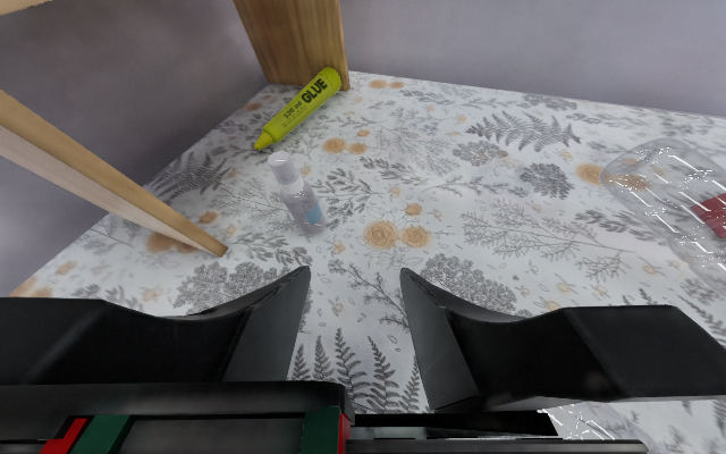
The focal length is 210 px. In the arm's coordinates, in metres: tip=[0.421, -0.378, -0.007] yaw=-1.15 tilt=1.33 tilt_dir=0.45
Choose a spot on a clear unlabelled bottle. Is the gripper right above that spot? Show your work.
Clear unlabelled bottle: pixel (660, 190)
Where the gripper would land: (365, 292)
Gap right in the image ~ 0.284 m
Gap up in the image ~ 0.080 m
Image right, in the arm's axes = (cos(yaw), sin(yaw)) = (cos(-1.15), sin(-1.15)) = (0.408, -0.913)
Image up, in the arm's axes = (-sin(yaw), cos(yaw)) = (0.913, 0.408)
Move = gap right * image right + gap up * image up = 0.284 * (0.408, -0.913) + 0.080 * (0.913, 0.408) = (0.189, -0.227) m
New position = tip + move = (0.421, -0.378) + (0.189, -0.227) = (0.610, -0.605) m
Length of the move = sqrt(0.189**2 + (-0.227)**2) = 0.295 m
Lined up (within 0.02 m)? 0.295 >= 0.02, so no
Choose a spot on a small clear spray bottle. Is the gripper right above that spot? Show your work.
Small clear spray bottle: pixel (305, 200)
Where the gripper would land: (365, 292)
Gap right in the image ~ -0.054 m
Gap up in the image ~ 0.073 m
Image right, in the arm's axes = (cos(yaw), sin(yaw)) = (cos(-1.15), sin(-1.15)) = (0.408, -0.913)
Image up, in the arm's axes = (-sin(yaw), cos(yaw)) = (0.913, 0.408)
Move = gap right * image right + gap up * image up = -0.054 * (0.408, -0.913) + 0.073 * (0.913, 0.408) = (0.045, 0.079) m
New position = tip + move = (0.421, -0.378) + (0.045, 0.079) = (0.466, -0.299) m
Length of the move = sqrt(0.045**2 + 0.079**2) = 0.091 m
Lined up (within 0.02 m)? 0.091 >= 0.02, so no
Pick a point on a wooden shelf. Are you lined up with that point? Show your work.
Wooden shelf: pixel (70, 166)
Where the gripper would land: (365, 292)
Gap right in the image ~ -0.171 m
Gap up in the image ~ 0.043 m
Image right, in the arm's axes = (cos(yaw), sin(yaw)) = (cos(-1.15), sin(-1.15)) = (0.408, -0.913)
Image up, in the arm's axes = (-sin(yaw), cos(yaw)) = (0.913, 0.408)
Move = gap right * image right + gap up * image up = -0.171 * (0.408, -0.913) + 0.043 * (0.913, 0.408) = (-0.031, 0.174) m
New position = tip + move = (0.421, -0.378) + (-0.031, 0.174) = (0.390, -0.204) m
Length of the move = sqrt((-0.031)**2 + 0.174**2) = 0.177 m
Lined up (within 0.02 m)? 0.177 >= 0.02, so no
